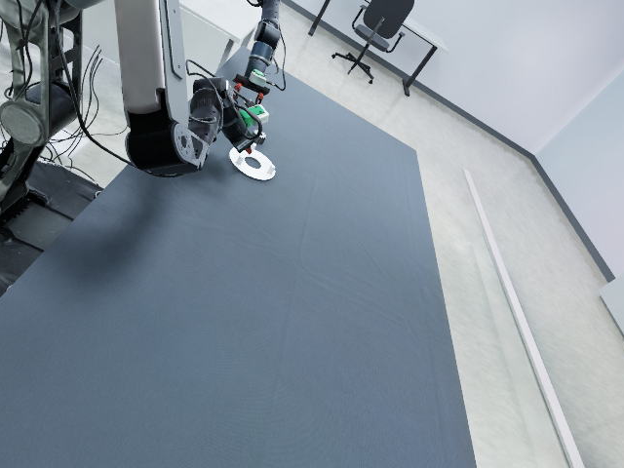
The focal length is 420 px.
The distance of the silver plate at (245, 169) from point (52, 228) is about 2.6 ft.
The Euclidean distance from point (330, 125) to point (331, 165) measures 1.0 ft.
A straight line from point (413, 256) to point (343, 198) would be 0.9 ft long.
